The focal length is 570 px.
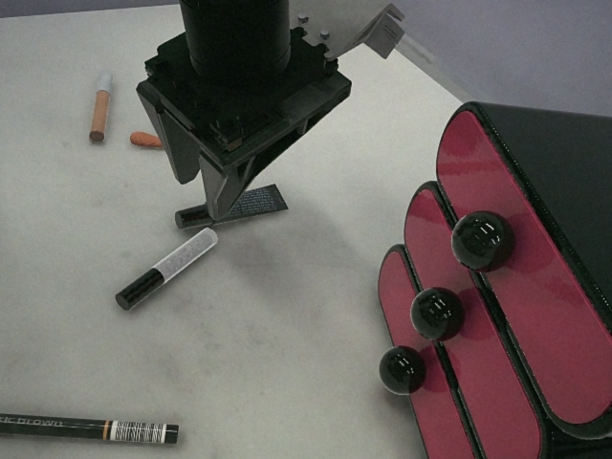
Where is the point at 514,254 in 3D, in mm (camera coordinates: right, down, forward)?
(102, 12, 277)

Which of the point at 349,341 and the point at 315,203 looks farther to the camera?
the point at 315,203

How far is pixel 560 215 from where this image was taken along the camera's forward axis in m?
0.259

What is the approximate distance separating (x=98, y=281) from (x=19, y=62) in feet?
0.962

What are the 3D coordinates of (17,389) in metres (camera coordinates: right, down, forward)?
(-0.171, 0.095, 0.336)

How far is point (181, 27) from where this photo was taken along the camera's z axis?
2.247 ft

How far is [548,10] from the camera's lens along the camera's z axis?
62.5cm

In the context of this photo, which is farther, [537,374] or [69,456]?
[69,456]

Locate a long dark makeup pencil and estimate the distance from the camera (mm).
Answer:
(26, 428), 312 mm

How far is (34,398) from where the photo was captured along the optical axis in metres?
0.334

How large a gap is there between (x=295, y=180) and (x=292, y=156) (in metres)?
0.036

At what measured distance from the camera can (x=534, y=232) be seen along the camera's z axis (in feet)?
0.865

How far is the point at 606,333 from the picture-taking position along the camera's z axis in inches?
8.69

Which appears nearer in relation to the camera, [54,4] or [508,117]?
[508,117]

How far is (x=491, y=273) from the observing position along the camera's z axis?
0.967 ft

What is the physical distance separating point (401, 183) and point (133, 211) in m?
0.258

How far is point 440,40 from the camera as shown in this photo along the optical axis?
75.3cm
